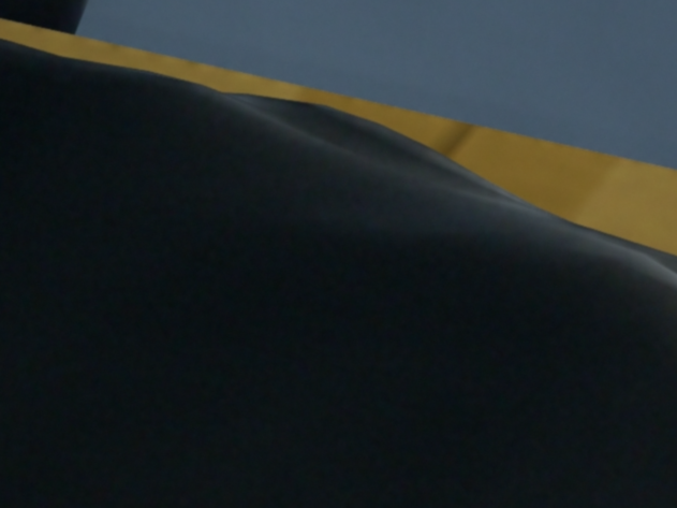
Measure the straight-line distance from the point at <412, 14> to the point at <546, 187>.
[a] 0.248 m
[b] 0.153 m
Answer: a
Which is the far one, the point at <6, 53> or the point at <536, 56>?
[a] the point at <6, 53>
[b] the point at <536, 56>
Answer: b
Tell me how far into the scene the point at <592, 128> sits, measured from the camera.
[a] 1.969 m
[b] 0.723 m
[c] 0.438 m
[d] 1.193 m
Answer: b
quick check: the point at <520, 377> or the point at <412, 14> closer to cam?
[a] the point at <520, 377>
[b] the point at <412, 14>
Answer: a
